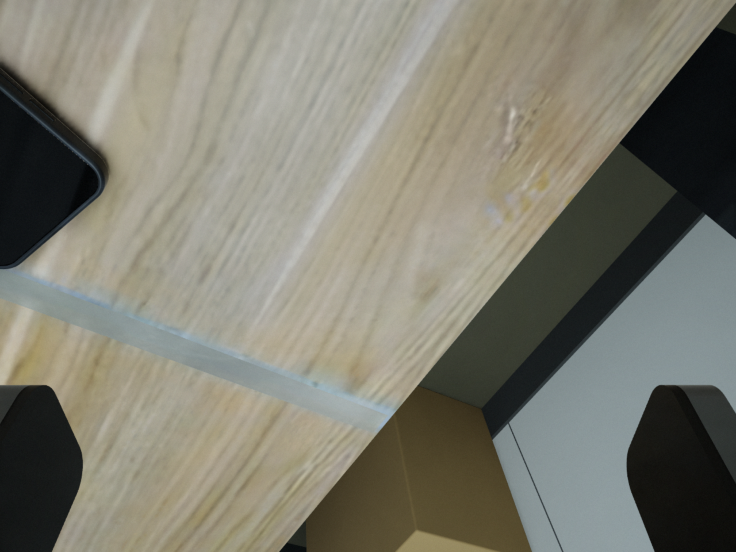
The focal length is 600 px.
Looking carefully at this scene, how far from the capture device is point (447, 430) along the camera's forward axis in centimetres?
149.5

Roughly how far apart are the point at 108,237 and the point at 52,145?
5.4 cm

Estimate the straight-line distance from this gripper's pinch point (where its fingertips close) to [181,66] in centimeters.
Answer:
20.7

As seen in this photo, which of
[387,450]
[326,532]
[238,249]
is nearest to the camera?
[238,249]

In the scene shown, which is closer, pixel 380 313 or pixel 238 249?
pixel 238 249

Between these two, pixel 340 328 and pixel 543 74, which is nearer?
pixel 543 74

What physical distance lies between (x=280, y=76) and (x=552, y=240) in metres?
1.208

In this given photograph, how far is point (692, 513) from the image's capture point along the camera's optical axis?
0.248 feet

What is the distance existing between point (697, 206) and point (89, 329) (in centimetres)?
50.6

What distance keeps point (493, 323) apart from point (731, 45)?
3.209 feet

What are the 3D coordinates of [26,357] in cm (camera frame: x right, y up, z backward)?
(-18.6, -4.4, -33.0)

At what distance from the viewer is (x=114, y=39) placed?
0.807ft

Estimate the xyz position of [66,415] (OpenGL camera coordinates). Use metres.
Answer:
(-0.178, -0.082, -0.356)

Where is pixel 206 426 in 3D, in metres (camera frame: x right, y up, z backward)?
(-0.100, -0.093, -0.374)

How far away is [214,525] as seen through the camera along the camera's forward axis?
429mm

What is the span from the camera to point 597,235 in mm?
1384

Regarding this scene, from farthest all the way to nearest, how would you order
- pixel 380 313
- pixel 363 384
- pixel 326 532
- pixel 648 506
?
1. pixel 326 532
2. pixel 363 384
3. pixel 380 313
4. pixel 648 506

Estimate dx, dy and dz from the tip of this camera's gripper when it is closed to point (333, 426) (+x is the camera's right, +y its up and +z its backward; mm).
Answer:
(-20, -78, -291)

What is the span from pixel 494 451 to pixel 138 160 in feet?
4.653

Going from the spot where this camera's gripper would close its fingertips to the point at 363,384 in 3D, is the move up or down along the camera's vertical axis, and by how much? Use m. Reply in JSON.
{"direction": "down", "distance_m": 0.048}

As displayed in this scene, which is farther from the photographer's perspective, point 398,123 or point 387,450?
point 387,450

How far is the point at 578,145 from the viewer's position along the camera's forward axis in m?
0.295

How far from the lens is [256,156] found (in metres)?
0.280

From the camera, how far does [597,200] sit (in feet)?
4.369

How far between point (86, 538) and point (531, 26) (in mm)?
427

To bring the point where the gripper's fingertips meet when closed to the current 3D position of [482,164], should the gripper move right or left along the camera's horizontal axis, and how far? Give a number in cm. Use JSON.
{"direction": "right", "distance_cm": 5.8}

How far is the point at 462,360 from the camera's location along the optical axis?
1.556 meters
